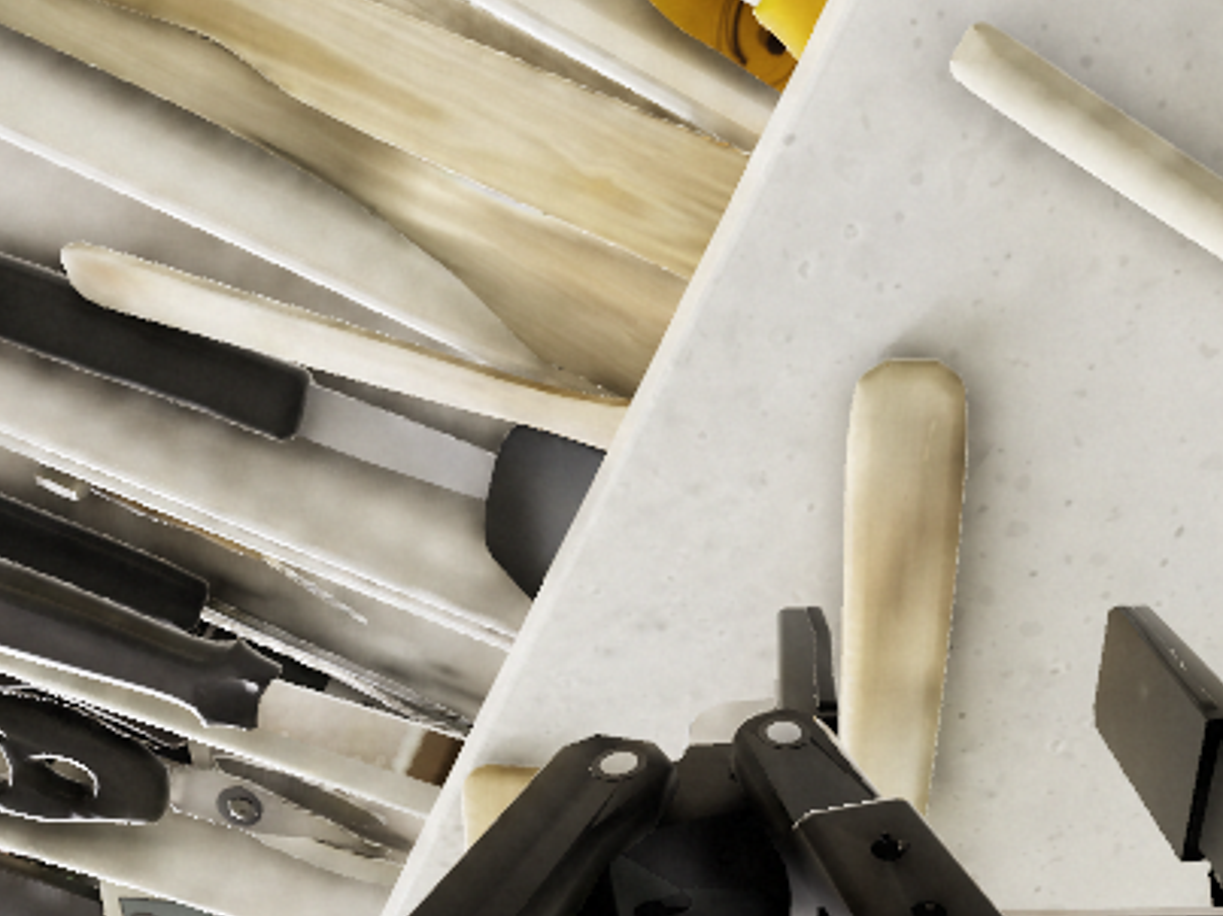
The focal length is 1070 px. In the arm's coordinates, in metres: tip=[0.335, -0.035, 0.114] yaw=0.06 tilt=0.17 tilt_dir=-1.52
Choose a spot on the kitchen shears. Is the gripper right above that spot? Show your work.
Kitchen shears: at (31, 738)
Where the gripper would land: (911, 499)
Error right in the picture ≈ -0.308 m
Error up in the picture ≈ -0.165 m
Picture right, in the arm's axes = (cos(yaw), sin(yaw)) = (cos(0.06), sin(0.06)) = (0.998, 0.060)
Picture up, in the arm's axes = (-sin(yaw), cos(yaw)) = (-0.060, 0.998)
Move = error right × picture right + error up × picture up = -0.308 × (0.998, 0.060) + (-0.165) × (-0.060, 0.998) = (-0.297, -0.183) m
Target = tip + move = (0.335, -0.035) + (-0.297, -0.183) = (0.038, -0.218) m
Length of the move = √((-0.297)² + (-0.183)²) = 0.349 m
Lined up (within 0.02 m)? 0.349 ≥ 0.02, so no
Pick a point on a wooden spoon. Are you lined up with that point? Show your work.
Wooden spoon: at (887, 550)
Where the gripper would land: (911, 499)
Error right in the picture ≈ -0.005 m
Error up in the picture ≈ -0.012 m
Picture right, in the arm's axes = (cos(yaw), sin(yaw)) = (cos(0.06), sin(0.06)) = (0.998, 0.060)
Picture up, in the arm's axes = (-sin(yaw), cos(yaw)) = (-0.060, 0.998)
Move = error right × picture right + error up × picture up = -0.005 × (0.998, 0.060) + (-0.012) × (-0.060, 0.998) = (-0.004, -0.012) m
Target = tip + move = (0.335, -0.035) + (-0.004, -0.012) = (0.331, -0.047) m
Length of the move = √((-0.004)² + (-0.012)²) = 0.013 m
Lined up (within 0.02 m)? 0.013 < 0.02, so yes
